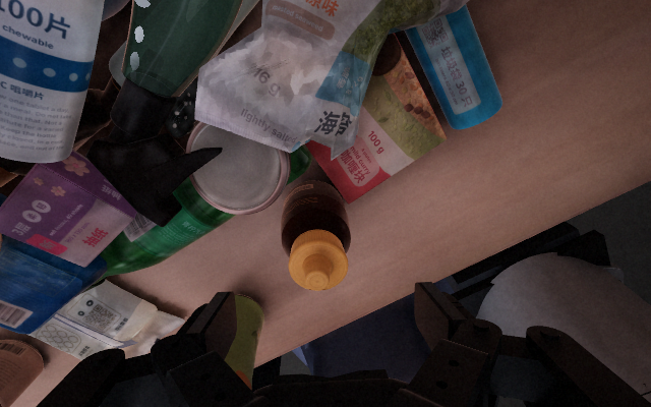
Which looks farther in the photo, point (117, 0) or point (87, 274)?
point (87, 274)

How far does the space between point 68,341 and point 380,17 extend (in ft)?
1.395

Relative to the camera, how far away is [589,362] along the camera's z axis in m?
0.081

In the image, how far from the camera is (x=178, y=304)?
13.76 inches

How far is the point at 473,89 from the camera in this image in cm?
22.1

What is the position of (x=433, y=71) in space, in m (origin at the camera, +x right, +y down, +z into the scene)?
(0.081, -0.099, 0.227)

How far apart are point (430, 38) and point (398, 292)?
0.859ft

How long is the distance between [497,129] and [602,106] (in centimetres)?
9.4

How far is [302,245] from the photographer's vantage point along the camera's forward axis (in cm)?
19.9

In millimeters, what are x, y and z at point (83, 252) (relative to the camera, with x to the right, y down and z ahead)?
(-173, 35, 216)

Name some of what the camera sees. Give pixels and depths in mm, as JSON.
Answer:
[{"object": "dark green translucent bottle", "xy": [156, 71], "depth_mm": 174}]

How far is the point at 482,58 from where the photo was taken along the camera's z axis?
217mm

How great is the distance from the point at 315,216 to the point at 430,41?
0.148 metres

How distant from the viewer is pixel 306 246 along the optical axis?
7.80 inches

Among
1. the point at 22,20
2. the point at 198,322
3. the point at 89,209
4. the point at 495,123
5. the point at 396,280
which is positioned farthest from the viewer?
the point at 396,280

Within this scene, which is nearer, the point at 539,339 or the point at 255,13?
the point at 539,339

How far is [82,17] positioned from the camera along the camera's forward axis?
5.79 inches

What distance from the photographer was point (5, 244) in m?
0.213
